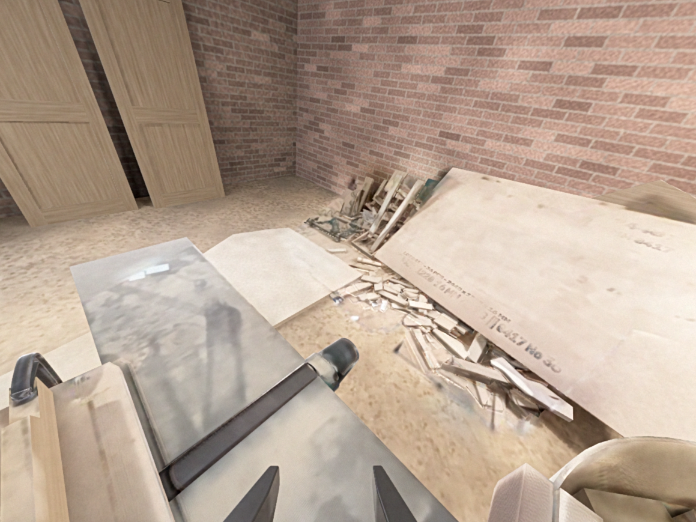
<question>Nearer to the end effector: pixel (387, 461) or pixel (627, 463)?</question>
<answer>Pixel (627, 463).</answer>
<question>Is the fingertip distance to pixel (692, 478) shorter than 42 centimetres? (yes/no)</question>
<answer>Yes.</answer>
